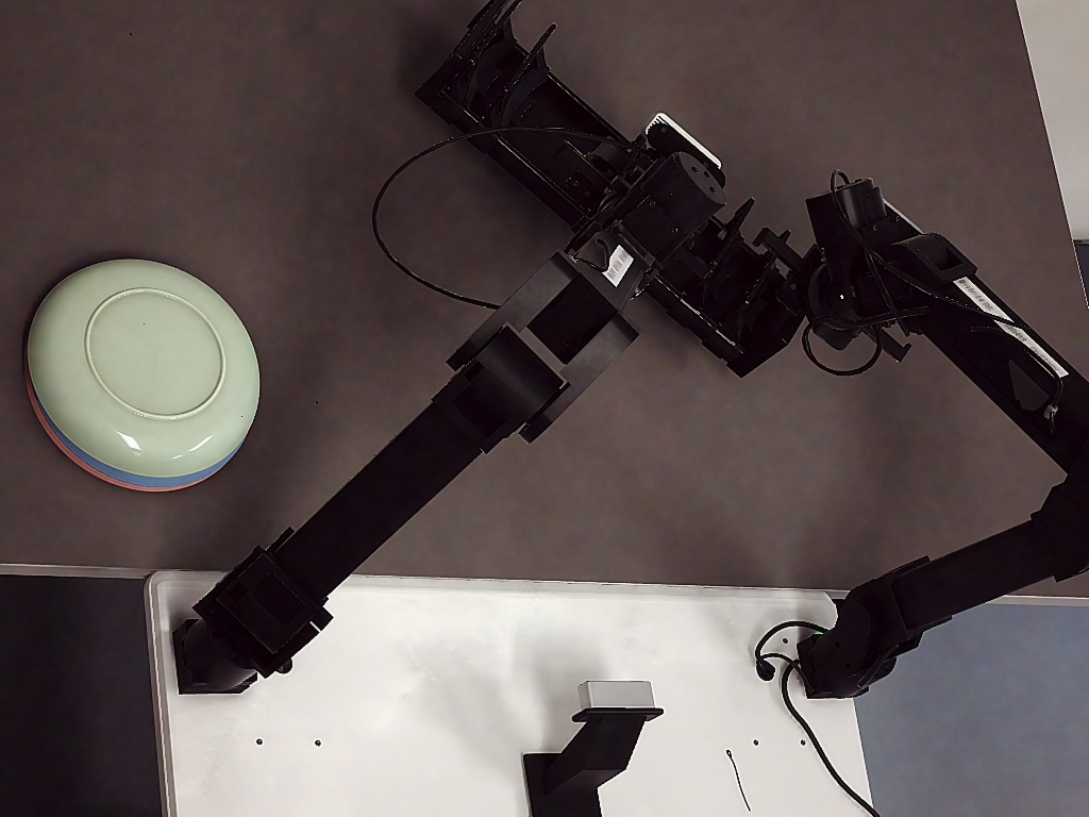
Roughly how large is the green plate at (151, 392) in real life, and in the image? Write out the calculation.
Physical size ≈ 19.0 cm
Edge pixels: (28, 368), (258, 368)
Size in the image = 258 - 28 = 230 px
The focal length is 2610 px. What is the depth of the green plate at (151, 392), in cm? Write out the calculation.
Depth = focal length * physical size / size in the image = 2610 * 19.0 / 230 = 215.6 cm
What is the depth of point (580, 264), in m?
1.929
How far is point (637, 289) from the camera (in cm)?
210.3
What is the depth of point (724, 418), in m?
2.436
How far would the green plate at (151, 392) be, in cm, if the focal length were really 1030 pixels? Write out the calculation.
Depth = focal length * physical size / size in the image = 1030 * 19.0 / 230 = 85.1 cm
